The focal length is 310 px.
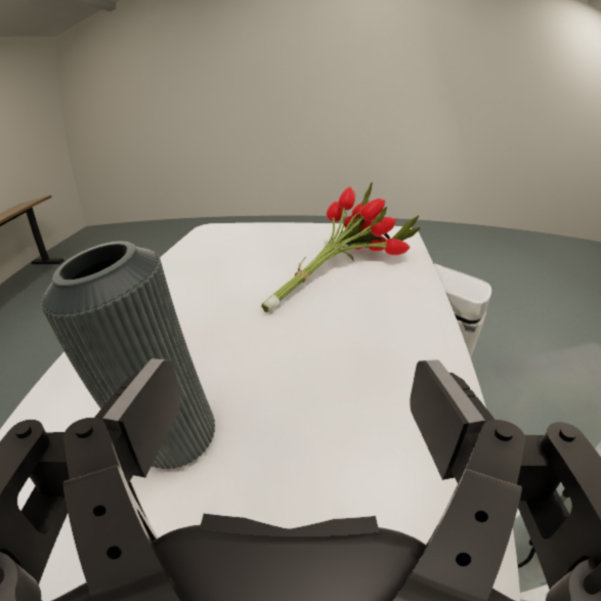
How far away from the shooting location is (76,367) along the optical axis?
17.7 cm

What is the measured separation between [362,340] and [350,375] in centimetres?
6.5

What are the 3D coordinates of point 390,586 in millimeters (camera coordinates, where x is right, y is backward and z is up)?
(13, -32, -43)

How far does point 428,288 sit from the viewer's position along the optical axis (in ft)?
1.64

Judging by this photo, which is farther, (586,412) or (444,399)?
(586,412)

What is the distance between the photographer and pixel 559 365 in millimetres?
1213

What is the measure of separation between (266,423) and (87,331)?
0.20 meters

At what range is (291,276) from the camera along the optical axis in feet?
1.82

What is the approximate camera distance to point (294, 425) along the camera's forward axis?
29.9cm

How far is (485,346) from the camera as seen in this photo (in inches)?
55.30

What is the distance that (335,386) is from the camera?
0.34 metres

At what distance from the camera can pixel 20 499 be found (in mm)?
190

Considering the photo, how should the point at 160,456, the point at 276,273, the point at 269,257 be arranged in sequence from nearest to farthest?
the point at 160,456, the point at 276,273, the point at 269,257

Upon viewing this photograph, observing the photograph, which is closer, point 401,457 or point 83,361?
point 83,361

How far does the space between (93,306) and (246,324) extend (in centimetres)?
29.4

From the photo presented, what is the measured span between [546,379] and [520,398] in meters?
0.23

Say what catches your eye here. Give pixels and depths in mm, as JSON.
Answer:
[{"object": "red flowers", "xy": [367, 218], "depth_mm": 551}]

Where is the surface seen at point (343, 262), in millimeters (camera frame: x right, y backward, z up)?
(82, -590, 72)
